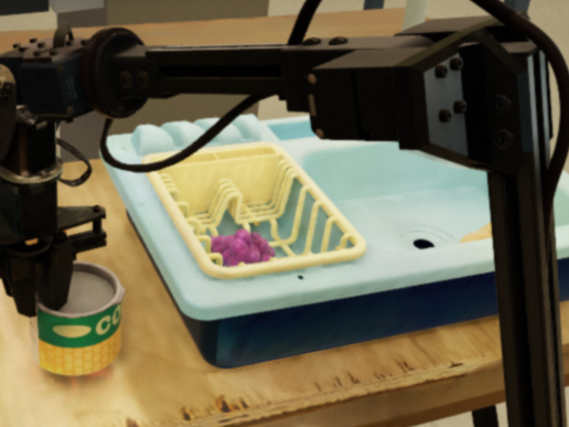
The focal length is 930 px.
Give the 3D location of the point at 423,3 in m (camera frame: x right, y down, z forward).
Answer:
(0.124, -0.187, 0.839)

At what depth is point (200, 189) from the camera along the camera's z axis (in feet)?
2.563

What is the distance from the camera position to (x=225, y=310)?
62.3cm

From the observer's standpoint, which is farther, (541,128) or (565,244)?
(565,244)

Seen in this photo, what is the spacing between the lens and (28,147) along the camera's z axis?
0.550m

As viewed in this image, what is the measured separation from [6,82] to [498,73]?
0.961 feet

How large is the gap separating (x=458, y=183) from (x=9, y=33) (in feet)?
1.591

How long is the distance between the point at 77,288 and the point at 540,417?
360 mm

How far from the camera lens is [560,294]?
788 mm

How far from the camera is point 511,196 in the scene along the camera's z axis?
0.380 metres

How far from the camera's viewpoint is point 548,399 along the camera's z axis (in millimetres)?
397

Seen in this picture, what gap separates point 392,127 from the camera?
34.8cm

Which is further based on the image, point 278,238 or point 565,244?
point 278,238

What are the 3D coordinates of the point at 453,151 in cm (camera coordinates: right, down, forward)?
(6.4, -2.3, 35.7)

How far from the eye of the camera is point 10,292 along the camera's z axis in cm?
62.6

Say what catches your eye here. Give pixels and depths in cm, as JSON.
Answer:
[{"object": "can", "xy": [64, 352], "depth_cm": 63.0}, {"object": "yellow dish rack", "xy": [242, 171], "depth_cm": 78.9}]

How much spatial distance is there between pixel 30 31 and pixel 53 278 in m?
0.443

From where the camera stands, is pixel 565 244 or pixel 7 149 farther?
pixel 565 244
